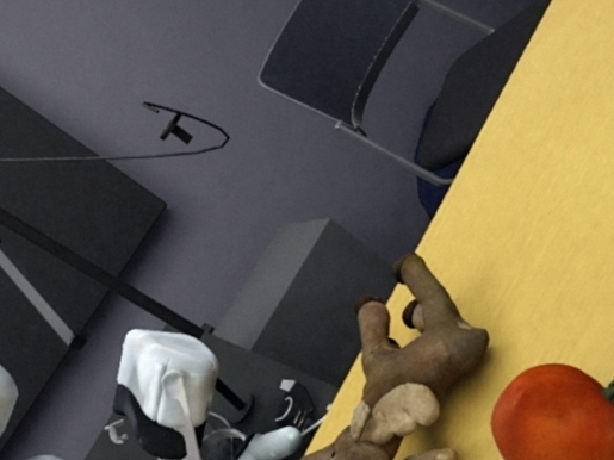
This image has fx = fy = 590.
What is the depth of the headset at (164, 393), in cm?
78.2
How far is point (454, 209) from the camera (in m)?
0.673
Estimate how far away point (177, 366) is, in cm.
72.8
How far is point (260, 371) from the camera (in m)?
1.017
